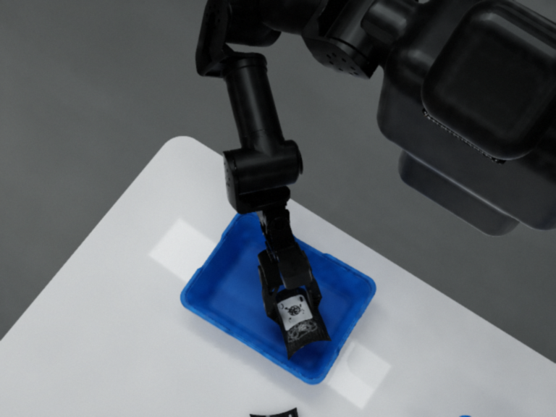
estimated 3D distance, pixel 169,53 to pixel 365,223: 0.9 meters
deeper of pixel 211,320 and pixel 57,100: pixel 57,100
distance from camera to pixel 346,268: 1.4 meters
